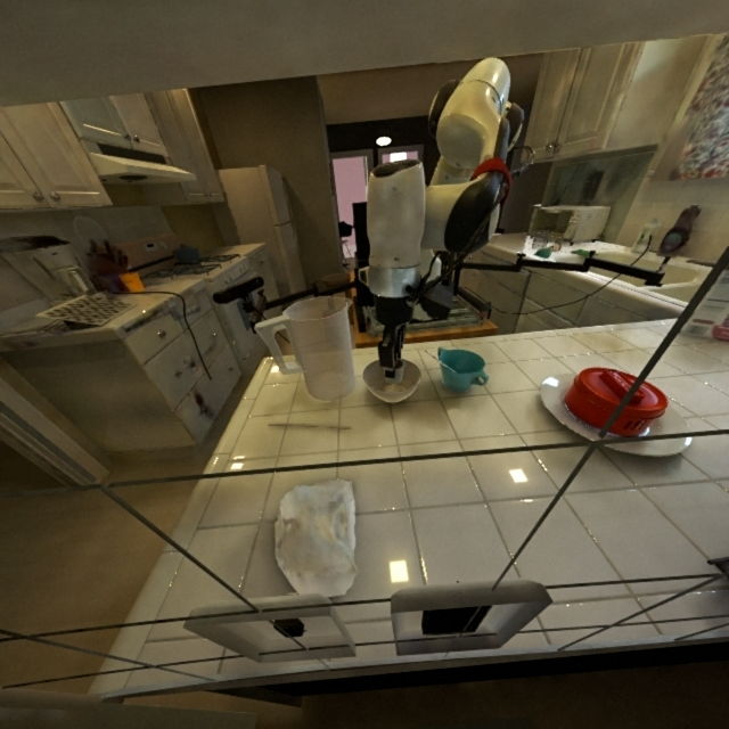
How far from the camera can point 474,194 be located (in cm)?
35.1

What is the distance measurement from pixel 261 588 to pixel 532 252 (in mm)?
2022

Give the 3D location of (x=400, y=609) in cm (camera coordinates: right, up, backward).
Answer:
(1.7, -11.4, -11.5)

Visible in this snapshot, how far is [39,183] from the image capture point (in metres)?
1.107

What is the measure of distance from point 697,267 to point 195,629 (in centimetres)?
196.6

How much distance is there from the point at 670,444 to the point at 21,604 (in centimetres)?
223.8

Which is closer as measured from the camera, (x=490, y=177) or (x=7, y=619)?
(x=490, y=177)

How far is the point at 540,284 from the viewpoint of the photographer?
4.606 ft

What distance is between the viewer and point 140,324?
3.936 ft

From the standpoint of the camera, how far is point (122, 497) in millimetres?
1415

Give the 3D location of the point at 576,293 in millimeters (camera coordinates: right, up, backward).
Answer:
(1014, 340, -1178)

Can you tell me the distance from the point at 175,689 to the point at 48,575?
166.7 cm

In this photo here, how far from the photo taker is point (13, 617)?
1.014 meters

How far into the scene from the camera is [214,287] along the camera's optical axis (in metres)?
1.780

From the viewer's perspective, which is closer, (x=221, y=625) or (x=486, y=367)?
(x=221, y=625)

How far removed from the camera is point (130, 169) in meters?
1.401

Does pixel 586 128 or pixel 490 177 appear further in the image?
pixel 586 128
